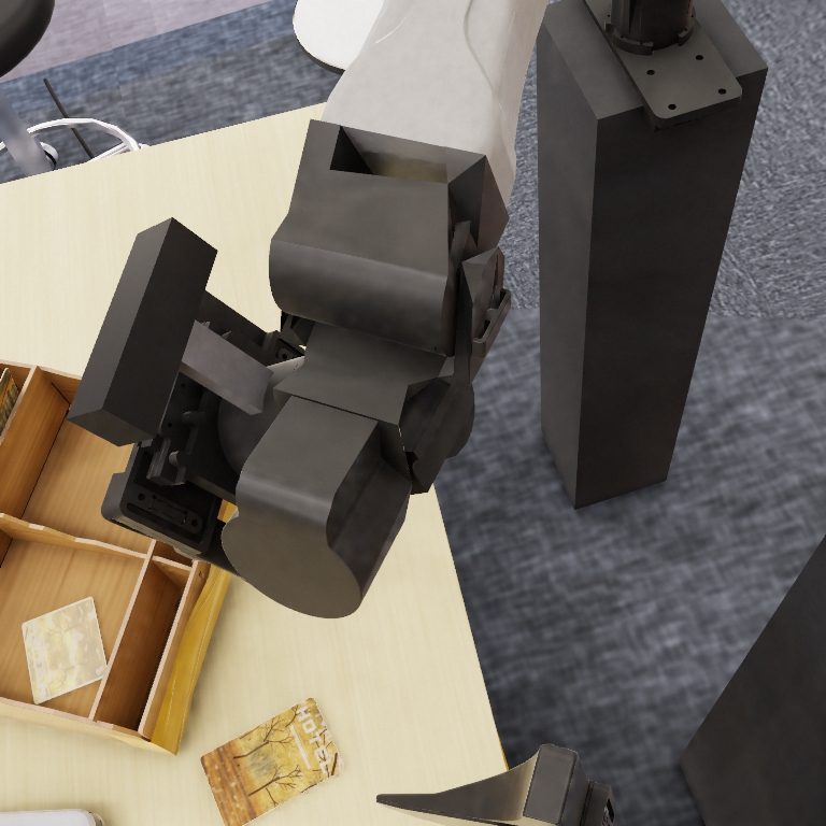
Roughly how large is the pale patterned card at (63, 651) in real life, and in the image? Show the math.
Physical size ≈ 4.9 cm
Endpoints: (55, 609), (72, 690)
Apparent size = √((72 − 55)² + (690 − 609)²) = 83 px
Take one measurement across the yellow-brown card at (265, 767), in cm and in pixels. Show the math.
Physical size ≈ 7.4 cm
Endpoints: (213, 796), (330, 732)
Apparent size = √((330 − 213)² + (796 − 732)²) = 133 px
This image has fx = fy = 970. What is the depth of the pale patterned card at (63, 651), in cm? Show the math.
Distance = focal length × physical size / apparent size = 970 × 4.9 / 83 = 57.3 cm
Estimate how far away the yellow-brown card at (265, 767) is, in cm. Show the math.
Distance = focal length × physical size / apparent size = 970 × 7.4 / 133 = 54.0 cm
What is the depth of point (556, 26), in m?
0.805
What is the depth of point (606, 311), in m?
0.981
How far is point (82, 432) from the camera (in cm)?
61.7
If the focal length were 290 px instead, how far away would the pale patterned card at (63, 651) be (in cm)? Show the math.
Distance = focal length × physical size / apparent size = 290 × 4.9 / 83 = 17.1 cm
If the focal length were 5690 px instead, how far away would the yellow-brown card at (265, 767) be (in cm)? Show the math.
Distance = focal length × physical size / apparent size = 5690 × 7.4 / 133 = 316.6 cm
